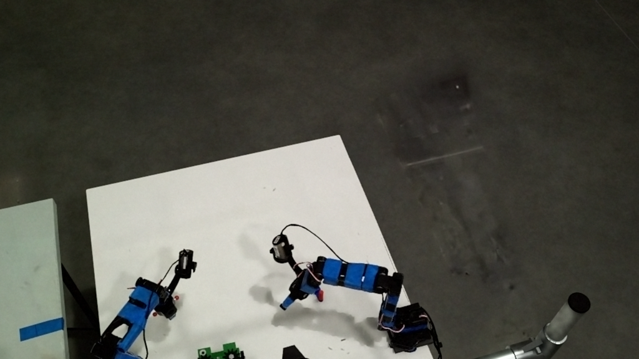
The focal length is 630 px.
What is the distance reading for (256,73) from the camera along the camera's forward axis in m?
3.131

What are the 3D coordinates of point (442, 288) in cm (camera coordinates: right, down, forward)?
(48.1, 42.8, 244.9)

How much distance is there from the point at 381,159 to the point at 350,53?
703 mm

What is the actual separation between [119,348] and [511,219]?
1852 mm

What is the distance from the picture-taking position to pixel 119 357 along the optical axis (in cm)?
126.9

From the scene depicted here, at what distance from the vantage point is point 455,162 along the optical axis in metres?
2.822

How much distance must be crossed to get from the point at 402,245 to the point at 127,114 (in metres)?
1.423

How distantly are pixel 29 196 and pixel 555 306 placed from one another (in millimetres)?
2197

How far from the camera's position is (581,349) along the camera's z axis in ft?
7.598

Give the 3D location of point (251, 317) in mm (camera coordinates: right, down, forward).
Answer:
(-170, 346, 1571)

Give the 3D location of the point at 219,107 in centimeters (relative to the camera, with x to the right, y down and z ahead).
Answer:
(-47.7, -34.4, 298.8)

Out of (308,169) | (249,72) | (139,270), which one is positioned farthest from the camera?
(249,72)

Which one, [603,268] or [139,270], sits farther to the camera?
[603,268]

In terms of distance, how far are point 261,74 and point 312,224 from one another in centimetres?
155.5

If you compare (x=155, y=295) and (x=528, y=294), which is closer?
(x=155, y=295)

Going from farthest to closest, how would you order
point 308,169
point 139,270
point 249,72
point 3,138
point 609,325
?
point 249,72, point 3,138, point 609,325, point 308,169, point 139,270

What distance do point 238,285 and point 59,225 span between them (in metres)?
1.286

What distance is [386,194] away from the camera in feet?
8.889

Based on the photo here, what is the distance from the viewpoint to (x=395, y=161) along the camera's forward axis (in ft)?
9.247

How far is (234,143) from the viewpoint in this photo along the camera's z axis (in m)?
2.861

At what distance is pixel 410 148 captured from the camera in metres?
2.866

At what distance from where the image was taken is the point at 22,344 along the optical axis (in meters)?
1.515

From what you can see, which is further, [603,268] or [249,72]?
[249,72]
